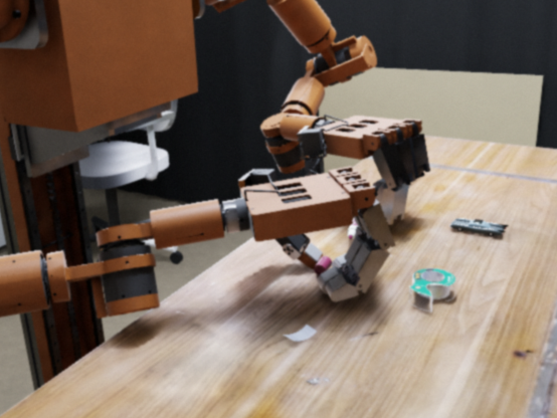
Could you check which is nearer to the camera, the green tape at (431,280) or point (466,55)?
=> the green tape at (431,280)
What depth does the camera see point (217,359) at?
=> around 29.9 inches
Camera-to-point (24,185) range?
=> around 45.4 inches
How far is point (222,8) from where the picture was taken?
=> around 54.8 inches
